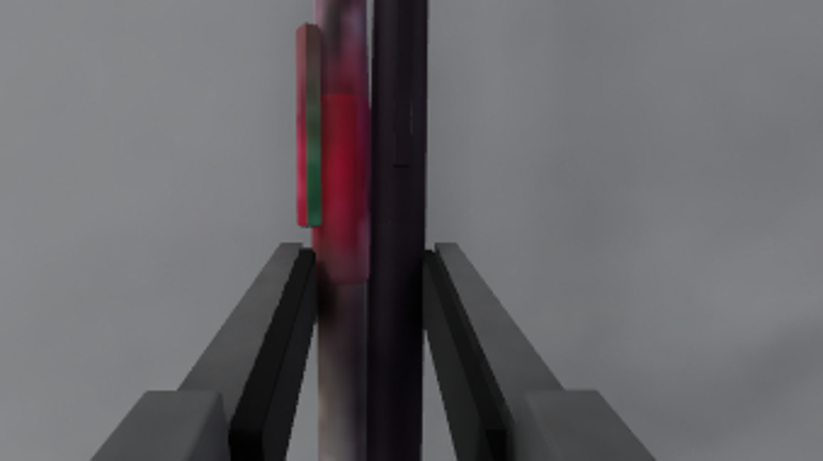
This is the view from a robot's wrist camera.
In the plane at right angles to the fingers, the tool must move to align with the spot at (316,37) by 0.009 metres left and 0.043 metres up.
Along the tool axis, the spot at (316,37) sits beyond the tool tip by 0.006 metres.
